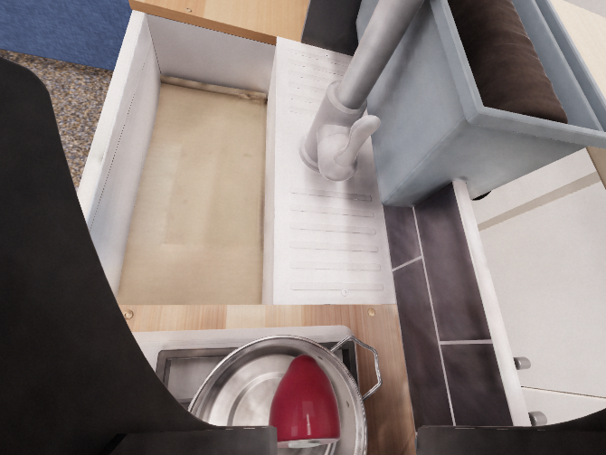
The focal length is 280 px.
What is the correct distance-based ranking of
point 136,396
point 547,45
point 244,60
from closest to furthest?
point 136,396
point 547,45
point 244,60

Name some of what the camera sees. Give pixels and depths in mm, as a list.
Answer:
- faucet (387, 34): 174 mm
- tap lever (344, 162): 225 mm

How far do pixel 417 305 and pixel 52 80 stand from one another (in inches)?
44.48

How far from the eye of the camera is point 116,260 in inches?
11.36

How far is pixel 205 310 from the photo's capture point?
21.3 centimetres

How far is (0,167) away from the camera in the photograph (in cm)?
1.8

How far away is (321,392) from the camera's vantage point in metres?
0.147

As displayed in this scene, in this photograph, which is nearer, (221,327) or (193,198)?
(221,327)

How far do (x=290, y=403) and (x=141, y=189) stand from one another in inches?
11.75

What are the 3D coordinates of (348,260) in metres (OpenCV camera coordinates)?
(0.044, 0.032, 0.256)

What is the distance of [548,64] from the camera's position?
17.9 cm

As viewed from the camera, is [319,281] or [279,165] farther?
[279,165]

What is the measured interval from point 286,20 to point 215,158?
0.655 ft

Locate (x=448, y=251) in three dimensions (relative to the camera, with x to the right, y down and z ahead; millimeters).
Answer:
(104, 17, 192)

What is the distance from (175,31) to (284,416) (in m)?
0.414

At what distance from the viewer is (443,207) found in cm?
20.0

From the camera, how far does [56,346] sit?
0.021m

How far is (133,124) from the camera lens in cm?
31.5
